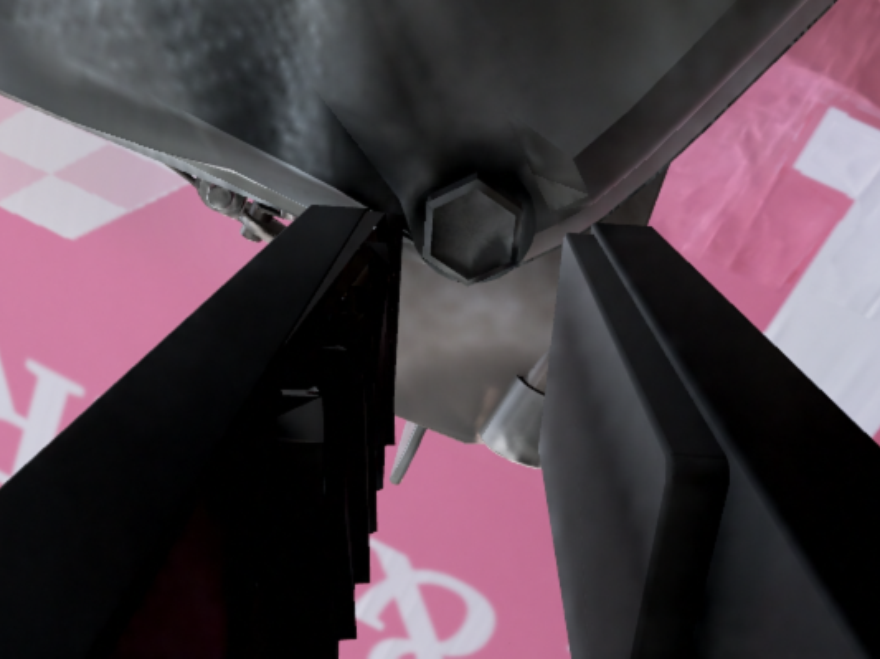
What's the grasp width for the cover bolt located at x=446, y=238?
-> 15 mm.
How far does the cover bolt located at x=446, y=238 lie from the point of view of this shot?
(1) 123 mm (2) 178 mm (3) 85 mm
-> 3
